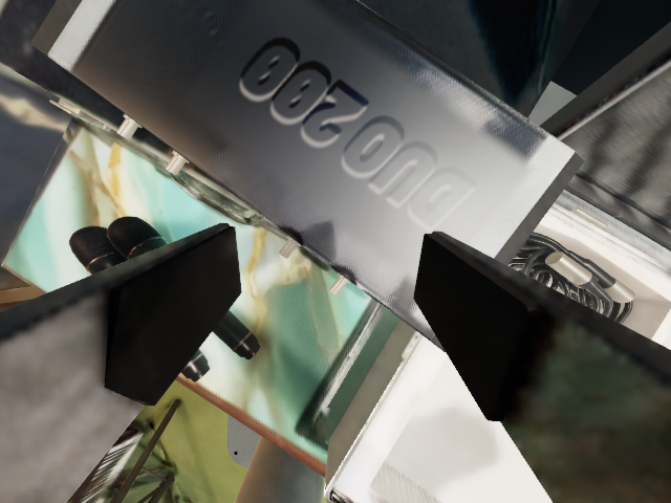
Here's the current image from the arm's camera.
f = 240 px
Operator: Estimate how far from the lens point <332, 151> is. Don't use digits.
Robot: one hundred eighty-nine millimetres
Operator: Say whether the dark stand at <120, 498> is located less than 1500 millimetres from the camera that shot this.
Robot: yes
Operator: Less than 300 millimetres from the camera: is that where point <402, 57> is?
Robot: yes
